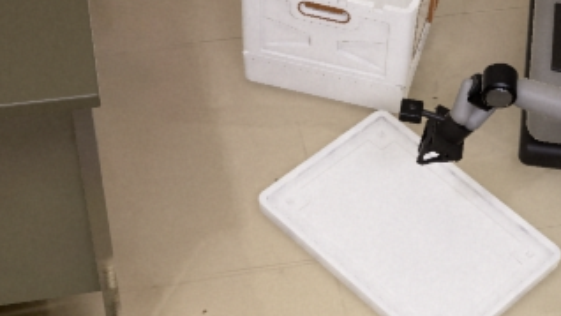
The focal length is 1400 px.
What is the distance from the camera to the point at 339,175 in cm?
292.5

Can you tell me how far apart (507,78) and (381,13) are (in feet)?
1.530

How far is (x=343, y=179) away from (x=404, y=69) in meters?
0.268

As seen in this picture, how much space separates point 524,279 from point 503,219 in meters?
0.159

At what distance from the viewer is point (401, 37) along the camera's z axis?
113.44 inches

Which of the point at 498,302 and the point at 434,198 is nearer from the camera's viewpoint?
the point at 498,302

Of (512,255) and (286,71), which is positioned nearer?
(512,255)

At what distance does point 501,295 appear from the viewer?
107.63 inches

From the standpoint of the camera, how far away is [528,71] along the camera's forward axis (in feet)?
9.840

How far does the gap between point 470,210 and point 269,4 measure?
59.4cm

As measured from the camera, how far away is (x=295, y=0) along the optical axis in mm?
2893

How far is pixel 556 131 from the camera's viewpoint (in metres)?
2.810

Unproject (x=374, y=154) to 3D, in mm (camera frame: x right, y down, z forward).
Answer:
(198, -8, 2961)

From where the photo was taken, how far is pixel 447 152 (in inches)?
100.64

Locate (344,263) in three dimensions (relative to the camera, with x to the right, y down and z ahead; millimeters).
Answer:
(127, 210, 2785)

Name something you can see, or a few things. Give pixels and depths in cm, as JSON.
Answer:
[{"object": "white plastic lid", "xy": [367, 191], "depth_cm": 289.8}]

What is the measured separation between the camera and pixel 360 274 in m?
2.768
